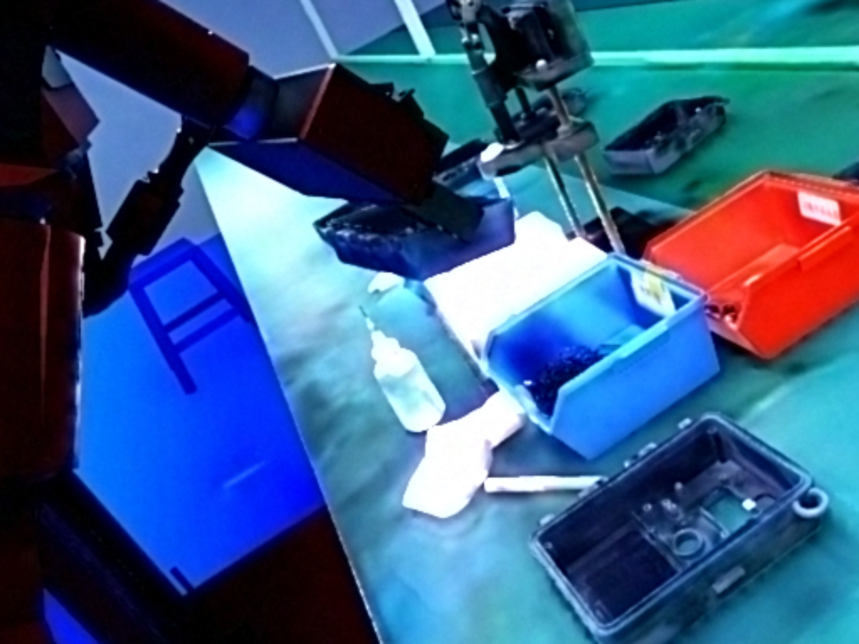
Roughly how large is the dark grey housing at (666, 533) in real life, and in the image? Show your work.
Physical span ≈ 13.8 cm
Opposite edges: (571, 605), (778, 450)
Apparent span = √((778 − 571)² + (605 − 450)²) = 259 px
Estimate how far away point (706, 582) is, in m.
0.39
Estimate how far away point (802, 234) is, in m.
0.64
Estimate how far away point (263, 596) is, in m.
1.21
